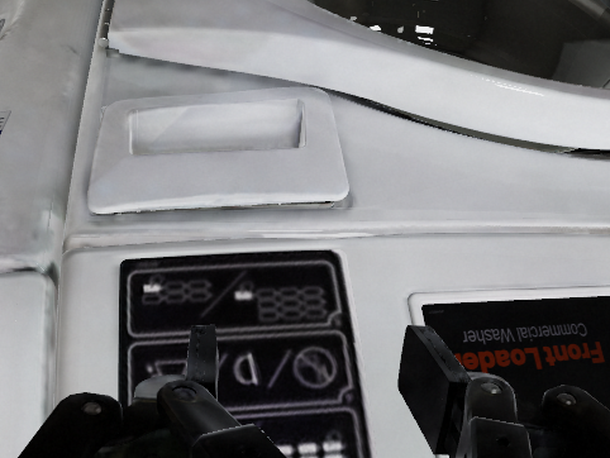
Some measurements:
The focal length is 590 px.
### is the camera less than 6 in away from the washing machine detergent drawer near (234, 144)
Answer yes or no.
no

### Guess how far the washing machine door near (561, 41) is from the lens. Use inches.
25.4 in

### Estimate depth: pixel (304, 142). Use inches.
13.3 in

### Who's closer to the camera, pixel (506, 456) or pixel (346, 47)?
pixel (506, 456)

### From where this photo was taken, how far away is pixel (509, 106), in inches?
14.4 in

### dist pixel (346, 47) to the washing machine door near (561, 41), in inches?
16.3 in

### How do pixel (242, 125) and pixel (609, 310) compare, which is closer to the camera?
pixel (609, 310)

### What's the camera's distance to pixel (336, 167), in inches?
12.7 in

